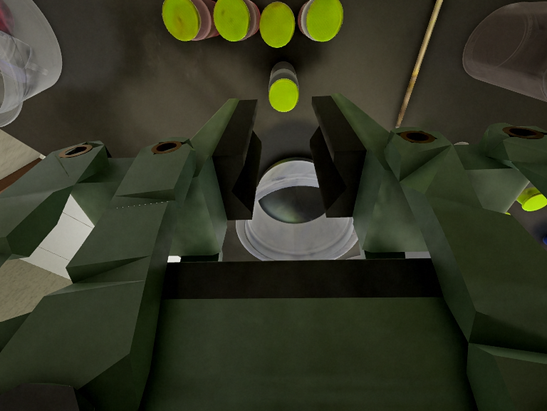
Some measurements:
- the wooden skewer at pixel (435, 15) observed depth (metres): 0.143
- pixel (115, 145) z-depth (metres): 0.209
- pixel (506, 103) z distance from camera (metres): 0.178
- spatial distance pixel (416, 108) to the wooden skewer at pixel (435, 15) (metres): 0.058
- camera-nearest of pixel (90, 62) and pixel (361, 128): pixel (361, 128)
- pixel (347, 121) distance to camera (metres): 0.069
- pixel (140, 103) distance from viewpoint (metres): 0.185
